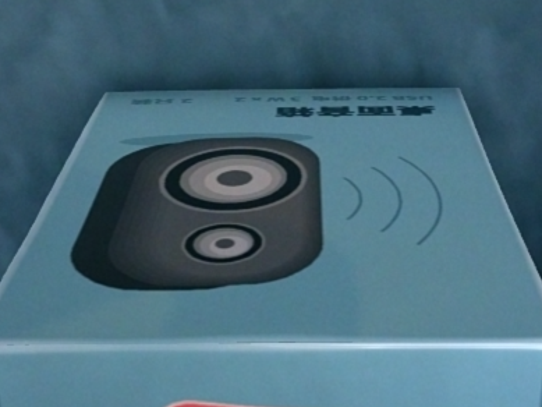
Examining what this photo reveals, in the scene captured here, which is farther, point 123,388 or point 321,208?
point 321,208

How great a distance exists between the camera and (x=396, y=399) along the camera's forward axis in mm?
114

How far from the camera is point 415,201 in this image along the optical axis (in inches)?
5.54

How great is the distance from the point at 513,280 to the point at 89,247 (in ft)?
0.190

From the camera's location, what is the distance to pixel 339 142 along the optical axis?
16.0 centimetres

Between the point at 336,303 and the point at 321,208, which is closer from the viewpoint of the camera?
the point at 336,303

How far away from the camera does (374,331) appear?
11.2 centimetres

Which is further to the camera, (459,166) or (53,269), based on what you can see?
(459,166)

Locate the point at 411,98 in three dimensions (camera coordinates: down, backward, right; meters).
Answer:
(-0.020, -0.177, 0.027)

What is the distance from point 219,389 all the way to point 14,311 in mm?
27

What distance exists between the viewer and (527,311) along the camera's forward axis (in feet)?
0.376

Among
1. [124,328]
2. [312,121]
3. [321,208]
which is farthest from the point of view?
[312,121]

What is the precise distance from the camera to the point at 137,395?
11.5 cm

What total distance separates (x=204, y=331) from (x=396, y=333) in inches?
0.91

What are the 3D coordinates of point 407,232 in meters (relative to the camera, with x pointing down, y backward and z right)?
(0.004, -0.133, 0.019)

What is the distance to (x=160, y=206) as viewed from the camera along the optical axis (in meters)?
0.142

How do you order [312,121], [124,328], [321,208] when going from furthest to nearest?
[312,121]
[321,208]
[124,328]

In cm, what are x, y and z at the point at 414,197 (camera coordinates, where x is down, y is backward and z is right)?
(-0.1, -14.2, 2.2)

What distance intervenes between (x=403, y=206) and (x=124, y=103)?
0.065 m

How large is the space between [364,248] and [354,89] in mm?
60

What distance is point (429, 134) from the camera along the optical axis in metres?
0.162

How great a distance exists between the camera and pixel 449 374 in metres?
0.112
